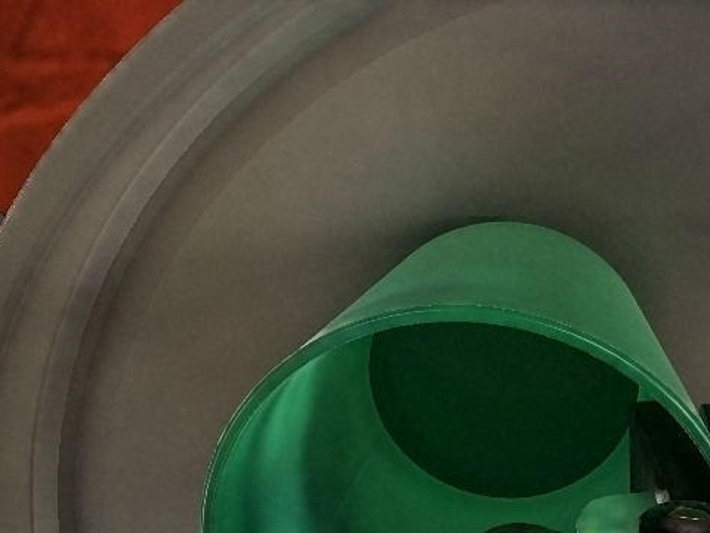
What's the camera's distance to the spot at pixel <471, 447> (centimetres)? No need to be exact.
21 centimetres
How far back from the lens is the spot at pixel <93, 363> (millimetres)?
244 millimetres
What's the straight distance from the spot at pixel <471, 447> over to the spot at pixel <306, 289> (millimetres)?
49 millimetres
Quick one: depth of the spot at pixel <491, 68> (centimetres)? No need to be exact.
21 centimetres
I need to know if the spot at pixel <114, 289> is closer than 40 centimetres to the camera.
yes
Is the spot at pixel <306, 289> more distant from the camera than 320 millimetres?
no
